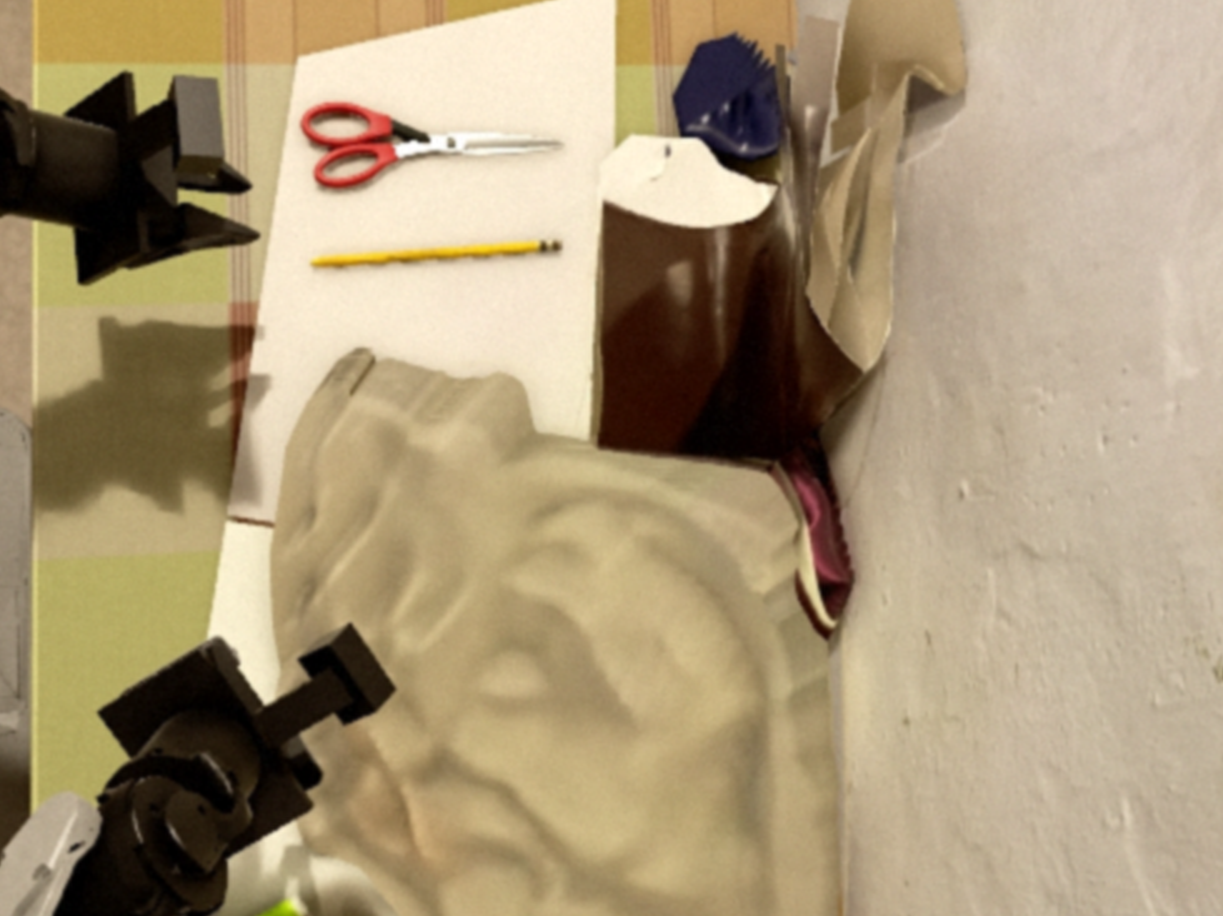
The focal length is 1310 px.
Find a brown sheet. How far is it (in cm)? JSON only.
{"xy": [744, 394], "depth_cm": 95.7}
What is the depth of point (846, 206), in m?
0.867
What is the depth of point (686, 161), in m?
0.959
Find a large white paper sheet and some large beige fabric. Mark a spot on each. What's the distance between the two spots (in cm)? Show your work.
Large white paper sheet: at (438, 81), depth ≈ 95.8 cm
Large beige fabric: at (694, 887), depth ≈ 88.8 cm
Gap across the image ≈ 59.6 cm
Depth gap = 95.8 − 88.8 = 7.0 cm
Total distance = √(gap across the image² + depth gap²) = √(59.6² + 7.0²) = 60.0 cm
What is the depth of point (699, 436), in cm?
95.2
